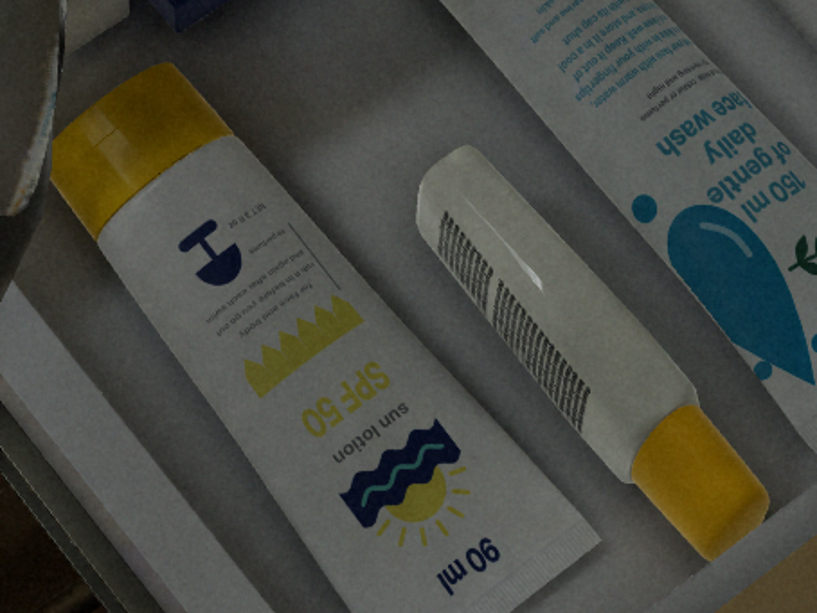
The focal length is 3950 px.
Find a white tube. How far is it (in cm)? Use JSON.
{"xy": [402, 493], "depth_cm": 95.5}
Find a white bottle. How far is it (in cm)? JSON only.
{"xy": [583, 315], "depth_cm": 95.1}
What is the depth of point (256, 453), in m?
0.958
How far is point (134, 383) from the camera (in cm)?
97.7
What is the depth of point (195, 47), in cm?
101.9
